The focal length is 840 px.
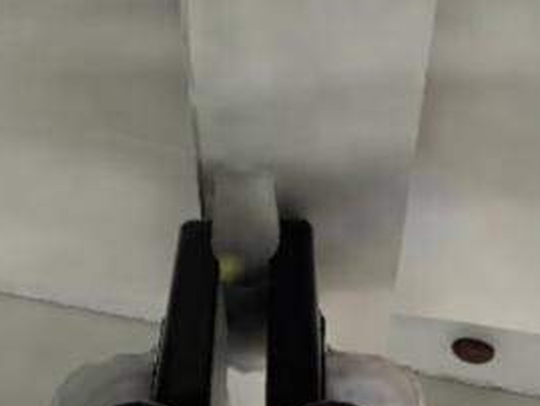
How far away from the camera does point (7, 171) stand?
0.202 m

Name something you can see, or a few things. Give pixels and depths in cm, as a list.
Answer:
- loose coffee bean (468, 348): 20.9 cm

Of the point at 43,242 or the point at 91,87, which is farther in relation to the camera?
the point at 43,242

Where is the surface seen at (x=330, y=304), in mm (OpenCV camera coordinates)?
(11, 18, 151)

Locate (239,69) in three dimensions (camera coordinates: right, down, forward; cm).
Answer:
(-0.4, -1.7, 10.8)

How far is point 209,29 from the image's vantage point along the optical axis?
0.332ft

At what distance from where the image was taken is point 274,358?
103mm

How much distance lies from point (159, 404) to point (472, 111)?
0.087 metres

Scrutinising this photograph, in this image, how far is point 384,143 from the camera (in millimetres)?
123

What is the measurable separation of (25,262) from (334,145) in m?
0.134

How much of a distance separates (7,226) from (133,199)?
1.61 inches

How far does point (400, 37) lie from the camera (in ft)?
0.358

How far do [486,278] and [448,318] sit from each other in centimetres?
1.9

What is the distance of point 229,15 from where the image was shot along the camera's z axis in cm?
10.0

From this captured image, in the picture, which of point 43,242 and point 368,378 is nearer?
point 368,378

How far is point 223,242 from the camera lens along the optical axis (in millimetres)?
117

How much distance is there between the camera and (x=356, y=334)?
0.160 meters

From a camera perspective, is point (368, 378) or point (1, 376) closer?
point (368, 378)
